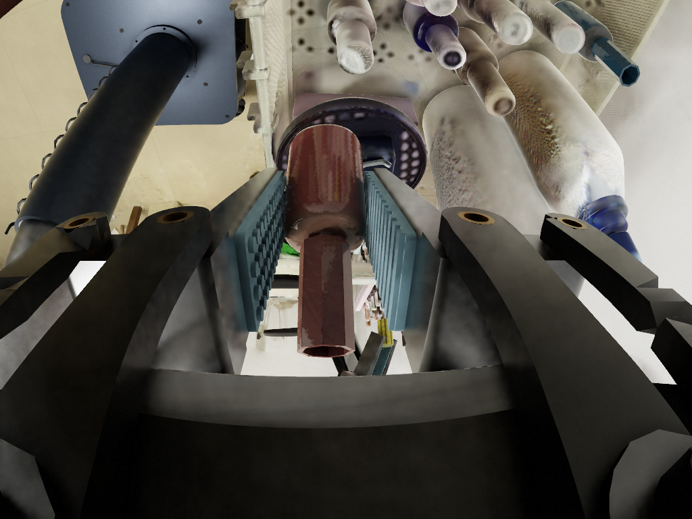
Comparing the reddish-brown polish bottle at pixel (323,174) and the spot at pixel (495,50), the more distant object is the spot at pixel (495,50).
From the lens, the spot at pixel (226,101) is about 81 centimetres away.
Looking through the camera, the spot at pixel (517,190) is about 16 centimetres away.
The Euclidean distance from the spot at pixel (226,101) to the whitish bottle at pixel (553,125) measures 88 centimetres.
